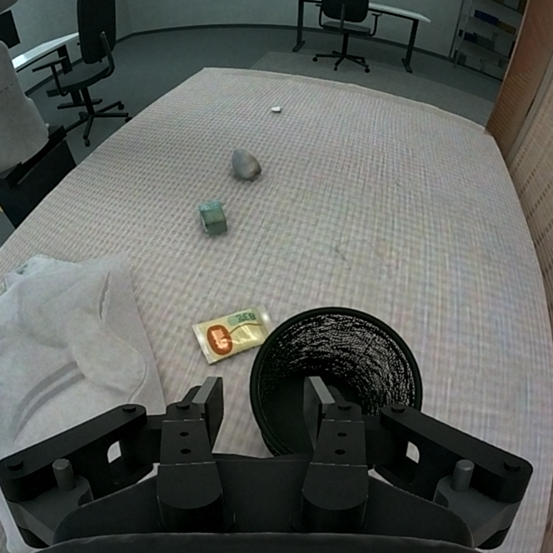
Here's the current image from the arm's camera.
Say the depth of the black mesh pen holder at pixel (286, 416). Answer in inches. Leave out the unit.
=> 8.8
what depth is pixel (182, 431) at
Answer in inches. Leave out the unit.
=> 2.9
Distance, the yellow candy packet at pixel (217, 332) to the grey stone at pixel (243, 165), in inches? Leave out the unit.
=> 8.6
State how much farther from the camera the small teal block at pixel (213, 222) is than the yellow candy packet at pixel (217, 332). Answer in inches. Leave out the unit.
=> 2.5
Please report the distance between the lens and pixel (143, 513). Answer in inches. Leave out the unit.
=> 1.8
The grey stone at pixel (243, 165) vs pixel (37, 163), which is nearer the lens?
=> grey stone at pixel (243, 165)
which is deeper pixel (311, 322) or pixel (256, 391)
=> pixel (311, 322)
